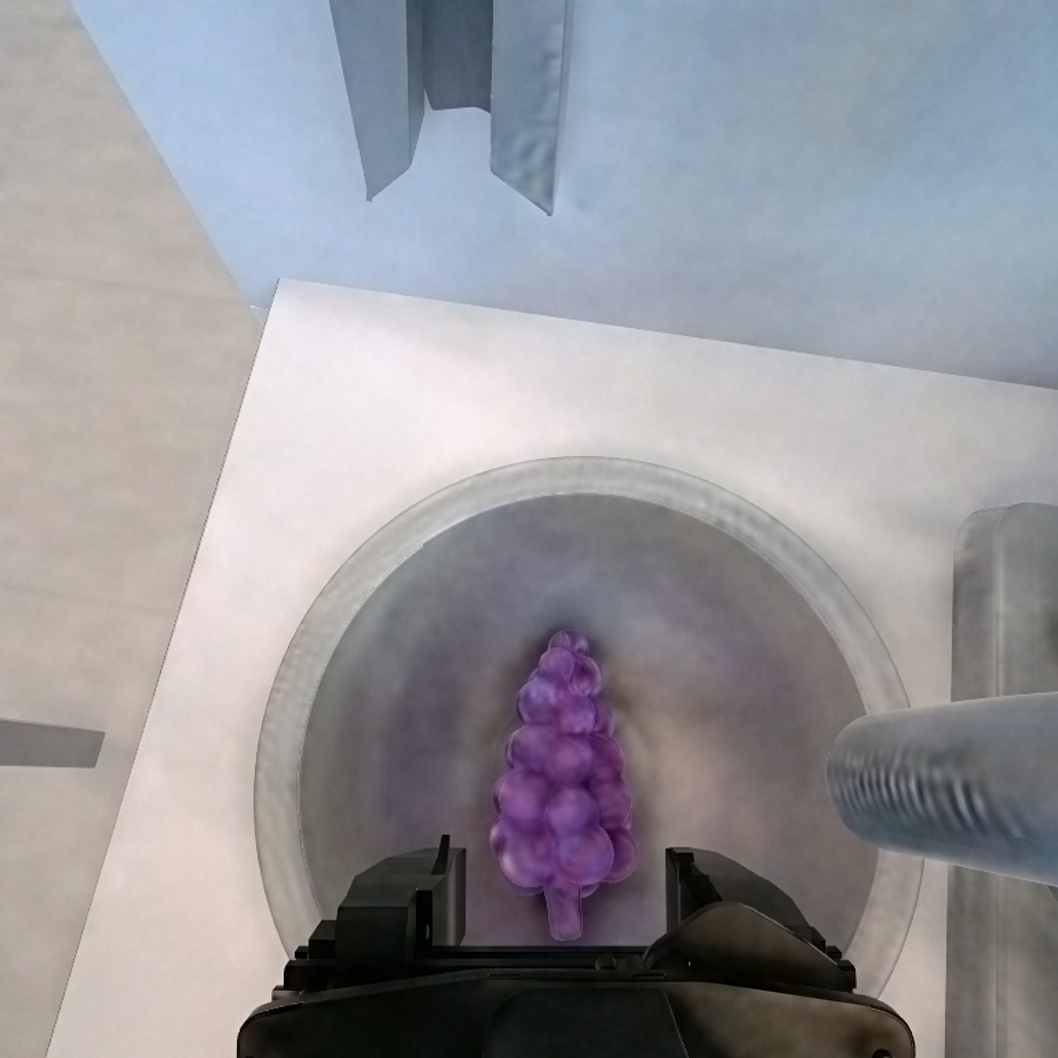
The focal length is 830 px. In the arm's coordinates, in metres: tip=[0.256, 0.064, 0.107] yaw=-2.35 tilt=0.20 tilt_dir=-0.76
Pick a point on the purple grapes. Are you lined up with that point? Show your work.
Purple grapes: at (566, 728)
Spot straight below the gripper: (559, 879)
Offset right in the image: about 0.002 m
Offset up in the image: about 0.039 m
Image right, in the arm's axes = (cos(yaw), sin(yaw)) = (cos(-2.35), sin(-2.35)) = (-0.703, -0.711)
Image up, in the arm's axes = (-sin(yaw), cos(yaw)) = (0.711, -0.703)
Move = offset right * image right + offset up * image up = 0.002 * (-0.703, -0.711) + 0.039 * (0.711, -0.703) = (0.026, -0.029) m
Target = tip + move = (0.256, 0.064) + (0.026, -0.029) = (0.282, 0.035) m
Length of the move = sqrt(0.026^2 + (-0.029)^2) = 0.039 m
Lined up (within 0.02 m)? 0.039 >= 0.02, so no
